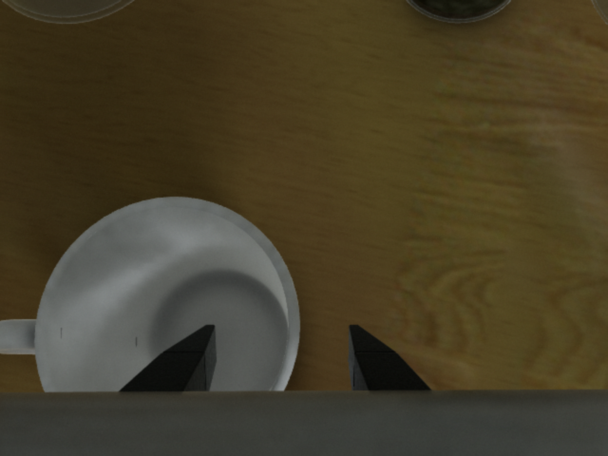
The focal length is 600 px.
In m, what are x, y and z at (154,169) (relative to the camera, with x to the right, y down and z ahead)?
(-0.073, -0.028, 0.292)

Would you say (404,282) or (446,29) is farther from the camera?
(446,29)

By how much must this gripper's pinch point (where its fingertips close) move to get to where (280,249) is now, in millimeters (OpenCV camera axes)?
(-4, -27, 93)

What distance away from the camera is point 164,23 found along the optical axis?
1.021 ft

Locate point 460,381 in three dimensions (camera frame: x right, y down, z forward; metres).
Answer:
(0.067, 0.066, 0.259)

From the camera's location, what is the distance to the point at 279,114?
0.295 metres

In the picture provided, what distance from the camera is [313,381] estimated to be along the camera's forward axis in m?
0.264

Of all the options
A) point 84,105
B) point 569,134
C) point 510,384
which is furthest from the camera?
point 84,105

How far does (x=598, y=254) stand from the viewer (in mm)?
268

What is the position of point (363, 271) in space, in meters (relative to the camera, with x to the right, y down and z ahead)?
(0.027, 0.020, 0.274)

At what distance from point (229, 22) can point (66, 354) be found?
0.190 meters

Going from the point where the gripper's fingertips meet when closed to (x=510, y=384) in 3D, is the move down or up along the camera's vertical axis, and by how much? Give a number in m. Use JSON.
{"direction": "down", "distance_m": 0.030}

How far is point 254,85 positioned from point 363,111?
0.056 m

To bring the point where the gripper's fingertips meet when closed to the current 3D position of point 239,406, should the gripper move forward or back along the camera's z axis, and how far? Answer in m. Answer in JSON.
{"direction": "back", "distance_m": 0.161}

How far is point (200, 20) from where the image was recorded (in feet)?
1.017

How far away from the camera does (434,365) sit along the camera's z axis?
0.859 feet

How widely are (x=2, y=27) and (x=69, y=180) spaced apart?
97 millimetres

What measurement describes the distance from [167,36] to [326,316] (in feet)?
0.540

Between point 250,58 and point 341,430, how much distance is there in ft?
0.971

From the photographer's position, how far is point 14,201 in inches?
11.54

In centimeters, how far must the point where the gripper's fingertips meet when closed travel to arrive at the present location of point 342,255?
9.6

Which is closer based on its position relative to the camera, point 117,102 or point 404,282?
point 404,282

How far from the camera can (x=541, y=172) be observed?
10.98 inches

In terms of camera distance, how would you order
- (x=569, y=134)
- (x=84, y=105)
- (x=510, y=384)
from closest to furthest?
(x=510, y=384), (x=569, y=134), (x=84, y=105)

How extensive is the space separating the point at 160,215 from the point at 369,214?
11.3 centimetres

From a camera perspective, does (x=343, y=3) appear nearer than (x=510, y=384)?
No

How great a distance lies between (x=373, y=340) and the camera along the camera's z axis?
17.4 cm
